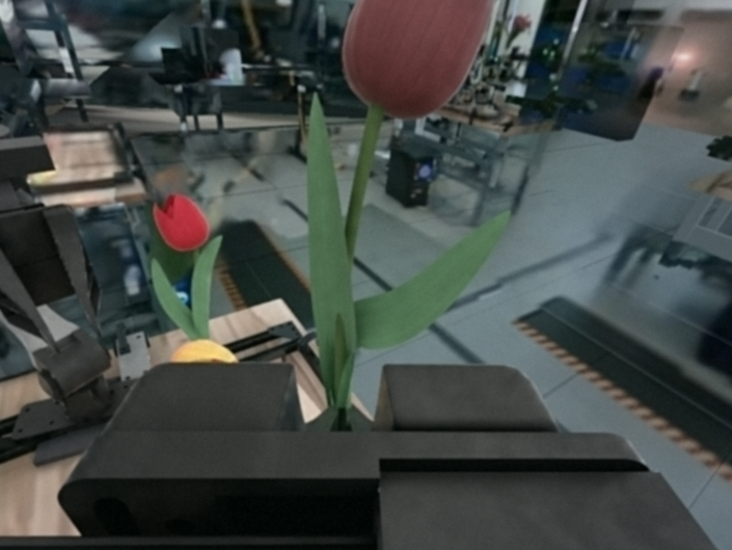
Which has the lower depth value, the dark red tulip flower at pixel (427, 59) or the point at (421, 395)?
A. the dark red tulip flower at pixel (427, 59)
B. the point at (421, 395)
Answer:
B
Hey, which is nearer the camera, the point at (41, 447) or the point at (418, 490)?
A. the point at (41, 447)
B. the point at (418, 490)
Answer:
B
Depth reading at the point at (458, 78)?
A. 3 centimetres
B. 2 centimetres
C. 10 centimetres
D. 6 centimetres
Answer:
C
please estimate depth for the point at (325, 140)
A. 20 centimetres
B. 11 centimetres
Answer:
B
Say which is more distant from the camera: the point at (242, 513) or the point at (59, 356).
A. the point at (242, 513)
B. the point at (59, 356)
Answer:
B
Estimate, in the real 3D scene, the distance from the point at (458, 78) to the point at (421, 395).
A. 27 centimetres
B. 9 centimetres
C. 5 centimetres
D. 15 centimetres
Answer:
B
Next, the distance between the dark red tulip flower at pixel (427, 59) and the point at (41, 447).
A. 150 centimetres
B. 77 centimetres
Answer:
B
